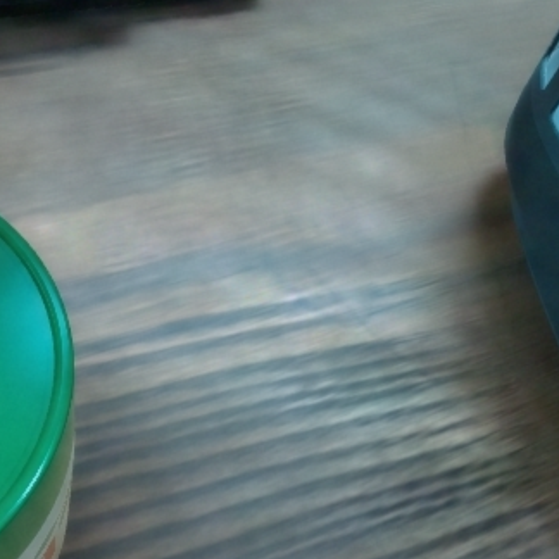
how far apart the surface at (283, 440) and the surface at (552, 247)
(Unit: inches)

It comes to 4.0 inches.

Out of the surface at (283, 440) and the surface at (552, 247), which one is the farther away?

I'd go with the surface at (552, 247).

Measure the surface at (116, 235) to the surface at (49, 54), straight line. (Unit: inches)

Straight line: 3.1 inches.

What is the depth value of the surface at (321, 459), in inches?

Roughly 7.2 inches.

